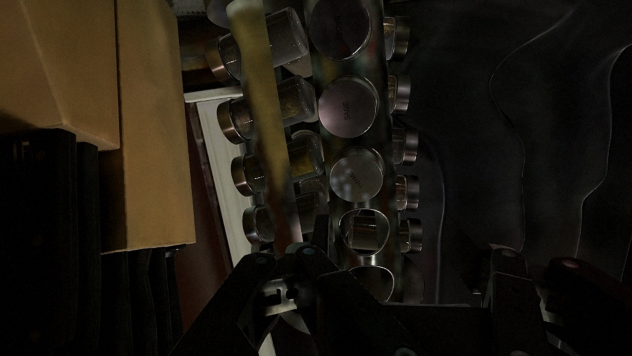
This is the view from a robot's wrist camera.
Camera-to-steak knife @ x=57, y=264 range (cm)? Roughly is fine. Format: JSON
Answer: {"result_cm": 13}
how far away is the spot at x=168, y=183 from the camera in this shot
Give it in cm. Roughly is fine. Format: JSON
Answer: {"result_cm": 22}
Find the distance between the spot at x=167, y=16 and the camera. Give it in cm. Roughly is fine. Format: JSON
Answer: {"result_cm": 27}
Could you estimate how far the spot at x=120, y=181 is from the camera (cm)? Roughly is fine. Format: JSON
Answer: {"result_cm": 17}
